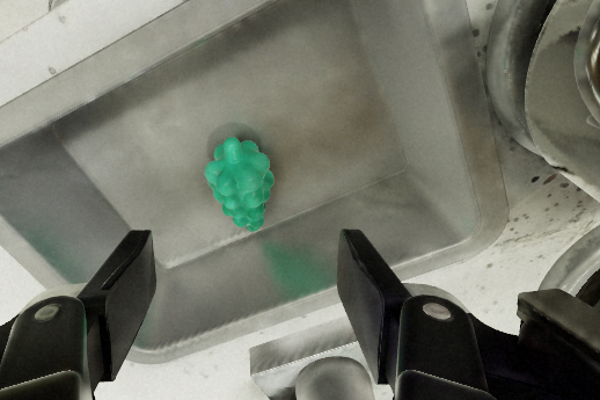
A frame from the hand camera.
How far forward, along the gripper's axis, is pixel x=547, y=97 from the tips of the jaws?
12mm
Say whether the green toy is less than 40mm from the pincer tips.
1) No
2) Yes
1) No
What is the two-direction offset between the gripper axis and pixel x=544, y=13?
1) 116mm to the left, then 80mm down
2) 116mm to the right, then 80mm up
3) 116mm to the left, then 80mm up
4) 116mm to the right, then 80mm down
2) 116mm to the right, then 80mm up
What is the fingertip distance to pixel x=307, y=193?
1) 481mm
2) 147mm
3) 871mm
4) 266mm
2) 147mm
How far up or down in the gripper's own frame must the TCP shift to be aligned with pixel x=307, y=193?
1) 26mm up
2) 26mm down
2) 26mm down
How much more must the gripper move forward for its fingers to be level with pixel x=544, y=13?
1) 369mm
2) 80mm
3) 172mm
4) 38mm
4) 38mm
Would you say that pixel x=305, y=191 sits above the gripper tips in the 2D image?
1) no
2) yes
2) yes
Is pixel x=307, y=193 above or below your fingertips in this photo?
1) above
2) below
1) above
